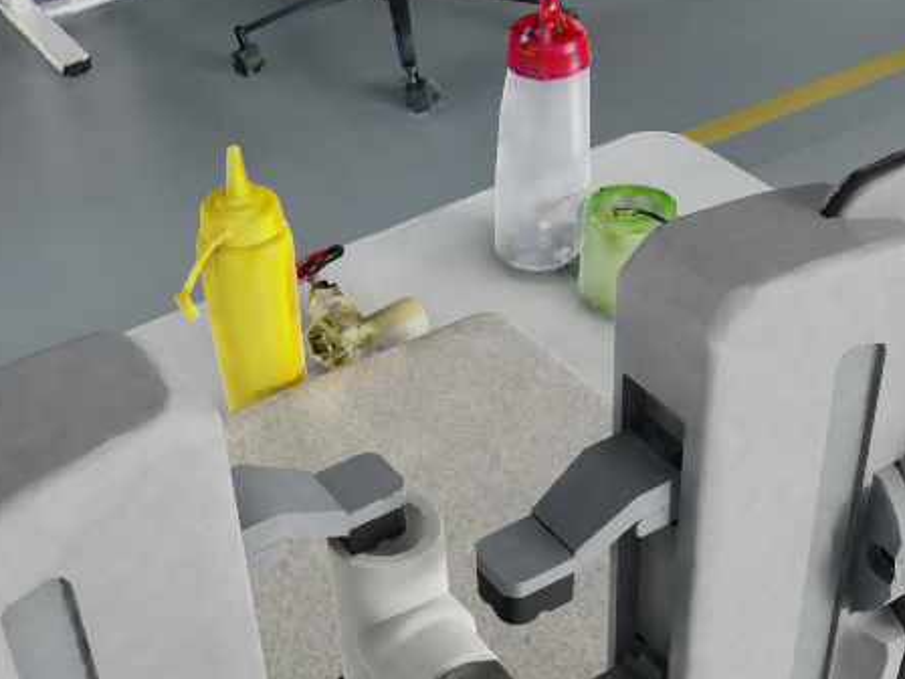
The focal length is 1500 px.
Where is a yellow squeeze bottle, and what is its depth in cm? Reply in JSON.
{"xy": [267, 300], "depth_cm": 76.8}
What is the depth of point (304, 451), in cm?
75.8
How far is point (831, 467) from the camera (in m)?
0.372
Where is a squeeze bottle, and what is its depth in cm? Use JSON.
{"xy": [538, 150], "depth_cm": 89.7}
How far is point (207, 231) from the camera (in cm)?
74.9
